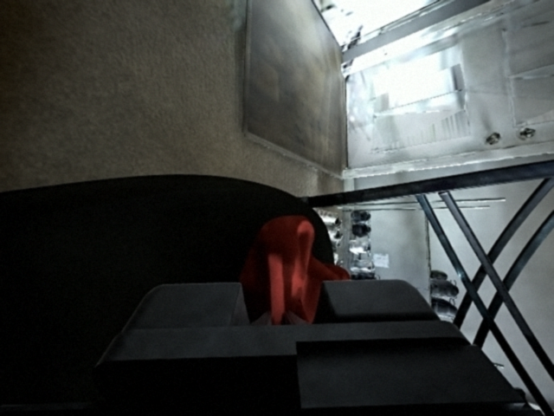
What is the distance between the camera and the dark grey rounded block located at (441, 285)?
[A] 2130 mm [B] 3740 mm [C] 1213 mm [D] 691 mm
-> [C] 1213 mm
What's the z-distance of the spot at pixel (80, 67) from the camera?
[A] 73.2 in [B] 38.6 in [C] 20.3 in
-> [C] 20.3 in
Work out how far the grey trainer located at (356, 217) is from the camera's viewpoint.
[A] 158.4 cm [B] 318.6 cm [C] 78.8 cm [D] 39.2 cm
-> [A] 158.4 cm
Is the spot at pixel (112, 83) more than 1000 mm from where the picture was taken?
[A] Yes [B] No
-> [B] No
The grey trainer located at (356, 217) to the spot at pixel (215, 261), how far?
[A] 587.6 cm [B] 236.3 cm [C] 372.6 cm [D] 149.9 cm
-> [D] 149.9 cm
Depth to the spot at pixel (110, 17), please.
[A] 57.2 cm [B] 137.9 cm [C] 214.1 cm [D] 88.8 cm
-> [A] 57.2 cm
